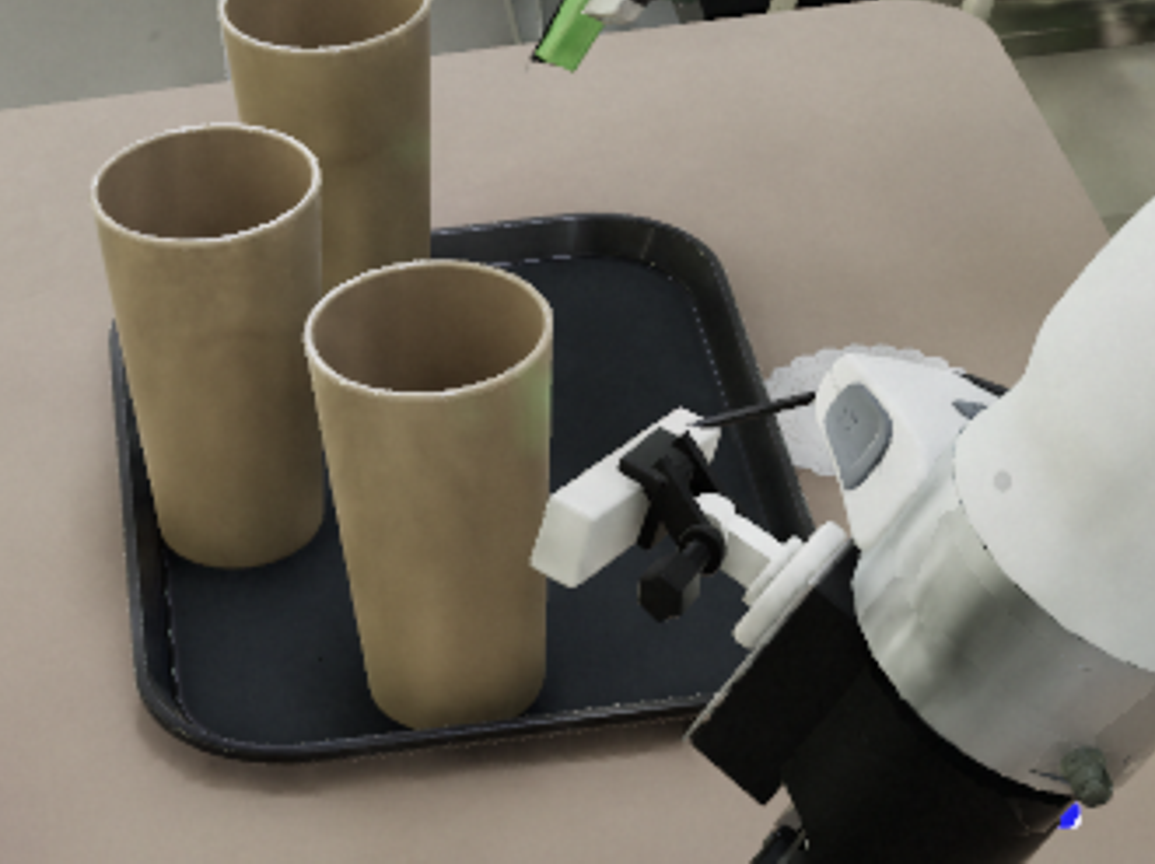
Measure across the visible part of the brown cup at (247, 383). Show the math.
Actual size ≈ 17.4 cm
Opposite edges: (192, 126), (284, 556)
Apparent size = sqrt((284 - 192)^2 + (556 - 126)^2) = 440 px
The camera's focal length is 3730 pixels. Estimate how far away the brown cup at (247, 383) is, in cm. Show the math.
Distance from the camera = focal length * actual size / apparent size = 3730 * 17.4 / 440 = 147.5 cm
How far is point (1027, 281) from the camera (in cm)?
161.6
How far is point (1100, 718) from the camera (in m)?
0.906
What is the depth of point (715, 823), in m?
1.329
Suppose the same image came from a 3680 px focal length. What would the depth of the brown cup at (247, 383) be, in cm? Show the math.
Distance from the camera = focal length * actual size / apparent size = 3680 * 17.4 / 440 = 145.5 cm
